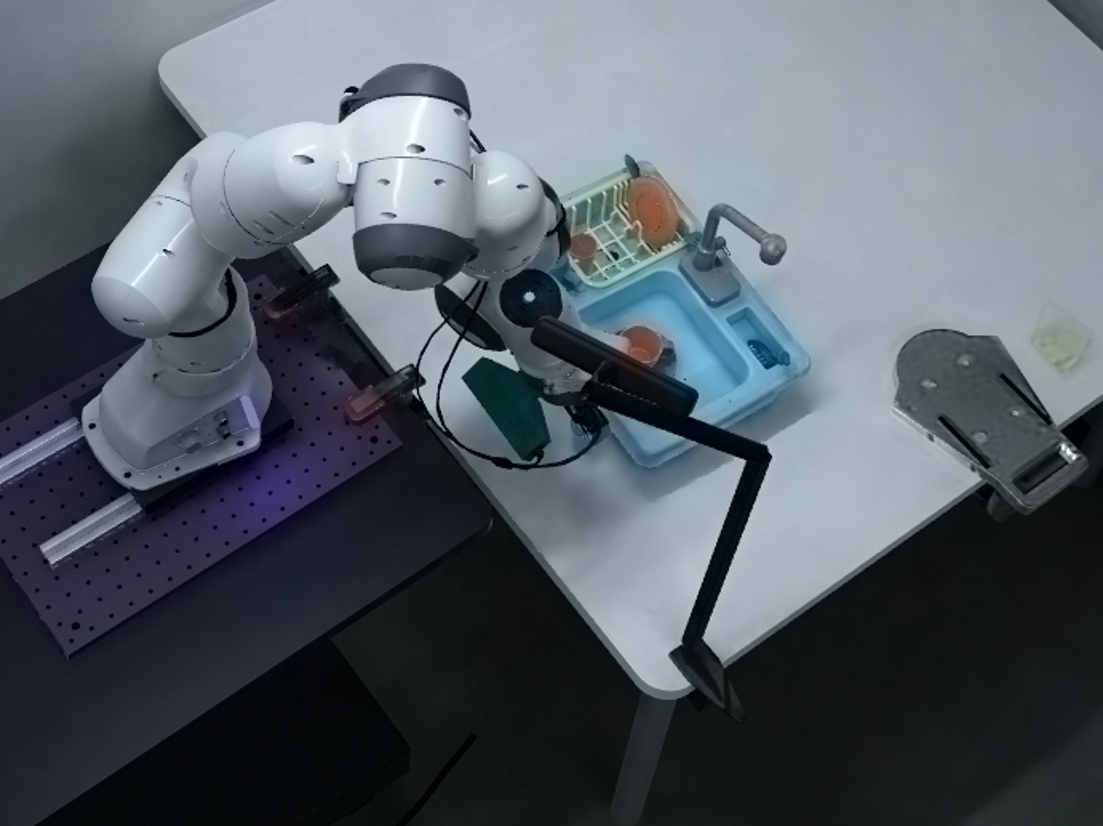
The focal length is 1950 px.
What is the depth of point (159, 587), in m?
2.222
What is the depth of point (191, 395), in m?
2.205
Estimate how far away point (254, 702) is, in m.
2.843
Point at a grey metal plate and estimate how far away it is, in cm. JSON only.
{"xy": [959, 376], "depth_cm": 260.1}
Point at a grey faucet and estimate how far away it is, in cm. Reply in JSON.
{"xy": [710, 281], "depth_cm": 254.2}
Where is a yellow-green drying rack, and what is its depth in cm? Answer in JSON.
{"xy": [675, 245], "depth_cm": 258.1}
